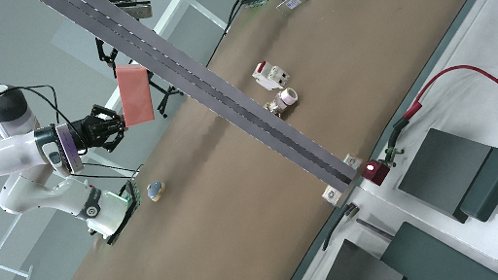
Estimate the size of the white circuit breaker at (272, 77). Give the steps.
Real size ~ 8.4 cm
Endpoints: (256, 67), (284, 85)
Size in the image = sqrt((284 - 256)**2 + (85 - 67)**2) = 33 px
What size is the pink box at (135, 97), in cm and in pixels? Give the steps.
Real size ~ 14.8 cm
Endpoints: (129, 64), (140, 123)
Size in the image = sqrt((140 - 129)**2 + (123 - 64)**2) = 60 px
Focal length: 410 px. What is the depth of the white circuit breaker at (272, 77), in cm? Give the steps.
Distance = focal length * real size / size in the image = 410 * 8.4 / 33 = 104.4 cm
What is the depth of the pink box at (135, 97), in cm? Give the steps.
Distance = focal length * real size / size in the image = 410 * 14.8 / 60 = 101.1 cm
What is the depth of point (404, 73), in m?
0.646
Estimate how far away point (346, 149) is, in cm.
66.7
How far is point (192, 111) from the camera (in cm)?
152.2
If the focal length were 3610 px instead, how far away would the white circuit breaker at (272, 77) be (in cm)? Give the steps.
Distance = focal length * real size / size in the image = 3610 * 8.4 / 33 = 918.9 cm
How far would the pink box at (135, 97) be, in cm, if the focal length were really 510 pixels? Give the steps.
Distance = focal length * real size / size in the image = 510 * 14.8 / 60 = 125.8 cm
